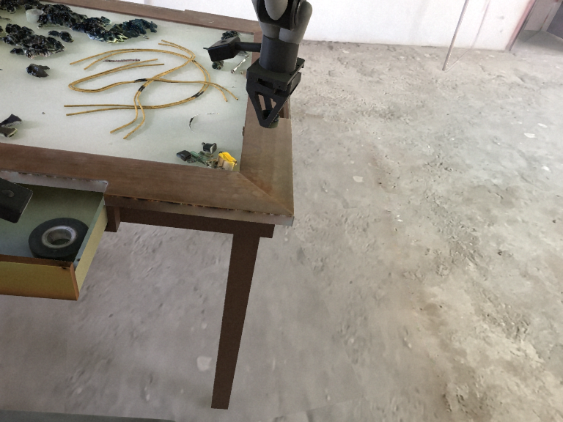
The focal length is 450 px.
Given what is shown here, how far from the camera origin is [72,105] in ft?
2.593

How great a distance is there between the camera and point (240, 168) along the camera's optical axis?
2.392 ft

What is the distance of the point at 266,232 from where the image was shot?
0.723 m

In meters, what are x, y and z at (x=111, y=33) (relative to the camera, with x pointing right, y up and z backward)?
(-0.374, 0.391, -0.995)

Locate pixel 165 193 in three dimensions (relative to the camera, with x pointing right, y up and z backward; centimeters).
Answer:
(-16.8, 2.5, -65.4)

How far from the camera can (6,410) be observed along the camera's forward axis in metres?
0.921

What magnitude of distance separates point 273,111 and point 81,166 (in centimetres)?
30.2

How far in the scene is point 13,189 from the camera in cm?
52.7

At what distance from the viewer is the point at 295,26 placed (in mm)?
625

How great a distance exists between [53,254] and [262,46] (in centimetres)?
41.4

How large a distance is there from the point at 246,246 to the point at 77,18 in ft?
2.311

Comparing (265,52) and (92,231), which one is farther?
(265,52)

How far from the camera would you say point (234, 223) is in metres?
0.709

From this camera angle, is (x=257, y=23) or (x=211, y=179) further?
(x=257, y=23)

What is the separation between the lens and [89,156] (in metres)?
0.689

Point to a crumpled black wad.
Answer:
(59, 21)

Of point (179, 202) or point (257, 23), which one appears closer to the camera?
point (179, 202)

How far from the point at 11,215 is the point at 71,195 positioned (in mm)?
193
